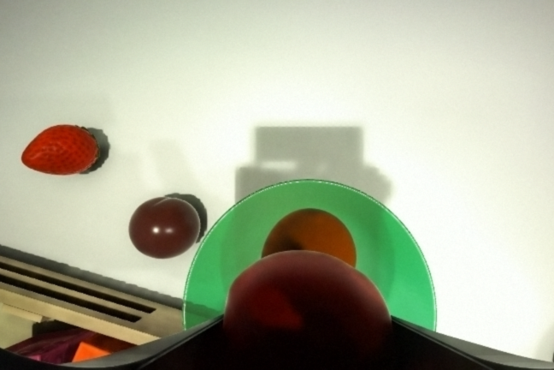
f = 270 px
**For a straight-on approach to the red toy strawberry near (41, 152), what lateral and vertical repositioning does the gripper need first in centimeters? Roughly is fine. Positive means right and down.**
-21, -4

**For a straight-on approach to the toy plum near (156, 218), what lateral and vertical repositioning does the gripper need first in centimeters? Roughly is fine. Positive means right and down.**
-11, 0

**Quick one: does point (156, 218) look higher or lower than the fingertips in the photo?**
higher

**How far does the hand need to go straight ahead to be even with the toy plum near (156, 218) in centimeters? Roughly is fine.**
9

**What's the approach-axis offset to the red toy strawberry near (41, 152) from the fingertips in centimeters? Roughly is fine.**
12

